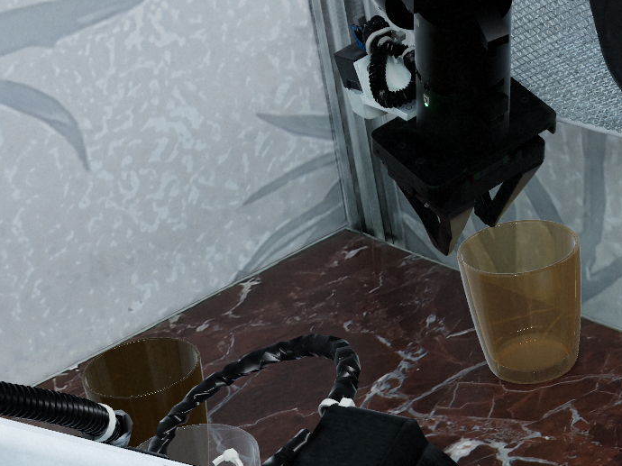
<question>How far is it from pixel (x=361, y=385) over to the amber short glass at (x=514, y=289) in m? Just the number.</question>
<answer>0.15</answer>
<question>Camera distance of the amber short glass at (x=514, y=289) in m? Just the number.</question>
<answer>1.36</answer>
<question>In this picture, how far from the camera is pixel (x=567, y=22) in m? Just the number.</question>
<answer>1.44</answer>
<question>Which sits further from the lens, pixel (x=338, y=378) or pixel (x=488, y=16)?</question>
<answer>pixel (x=488, y=16)</answer>
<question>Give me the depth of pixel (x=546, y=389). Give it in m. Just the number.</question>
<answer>1.40</answer>
